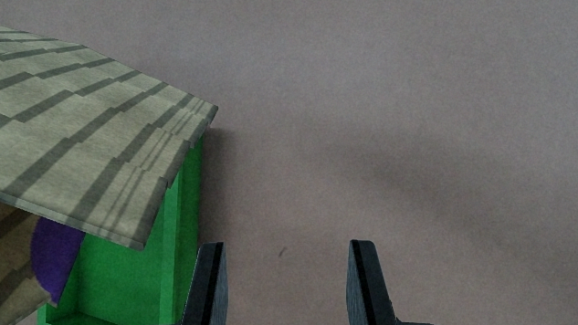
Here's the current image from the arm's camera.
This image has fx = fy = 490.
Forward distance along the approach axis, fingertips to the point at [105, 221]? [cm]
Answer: 6.2 centimeters.
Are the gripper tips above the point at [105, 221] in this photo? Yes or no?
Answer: No.
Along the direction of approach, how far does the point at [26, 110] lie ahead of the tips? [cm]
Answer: 13.9 centimeters.
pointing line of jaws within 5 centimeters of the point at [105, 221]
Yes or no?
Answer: No.
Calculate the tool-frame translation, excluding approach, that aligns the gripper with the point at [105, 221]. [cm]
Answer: Left: 7.5 centimeters, down: 2.6 centimeters.
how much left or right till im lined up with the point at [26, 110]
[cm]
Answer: Left: 13.9 centimeters.
